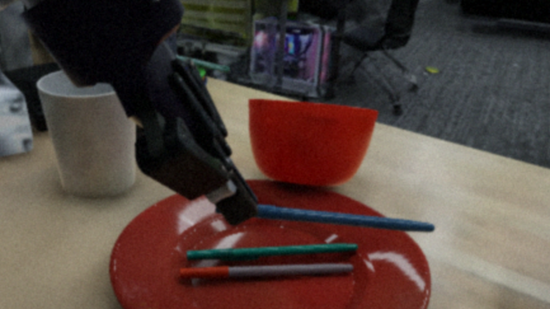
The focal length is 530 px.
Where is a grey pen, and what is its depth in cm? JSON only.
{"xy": [262, 272], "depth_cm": 45.2}
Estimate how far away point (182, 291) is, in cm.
43.4
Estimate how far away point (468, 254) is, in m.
0.503
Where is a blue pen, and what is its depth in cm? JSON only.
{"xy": [363, 219], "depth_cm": 35.7}
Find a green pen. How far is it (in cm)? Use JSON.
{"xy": [310, 249], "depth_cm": 47.5}
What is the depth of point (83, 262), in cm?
47.8
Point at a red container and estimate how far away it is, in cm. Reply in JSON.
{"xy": [319, 140], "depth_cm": 51.8}
